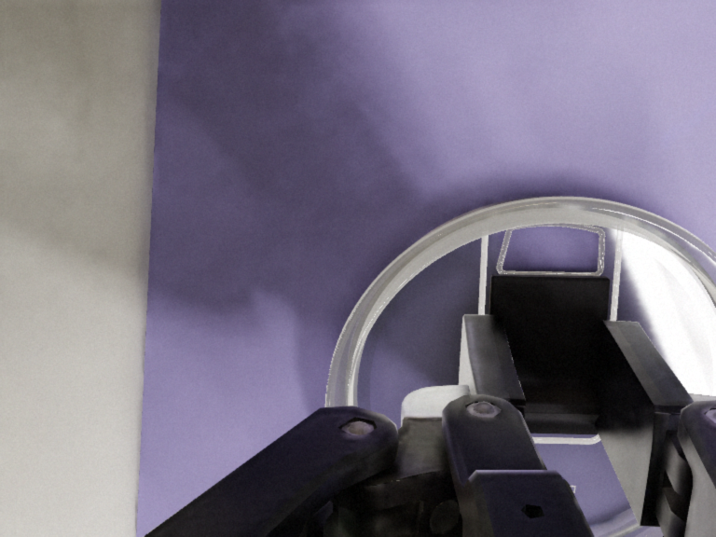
The depth of the spot at pixel (247, 282) is 17.0 centimetres.
The distance of the spot at pixel (247, 282) from the spot at pixel (600, 306) is about 7.0 centimetres.
The camera sees the spot at pixel (172, 353) at a depth of 17.6 centimetres.
The spot at pixel (64, 31) has a depth from the camera of 15.8 centimetres.
The camera sees the spot at pixel (175, 509) at a depth of 18.8 centimetres.
The camera is separated from the spot at pixel (131, 83) by 16.1 centimetres.
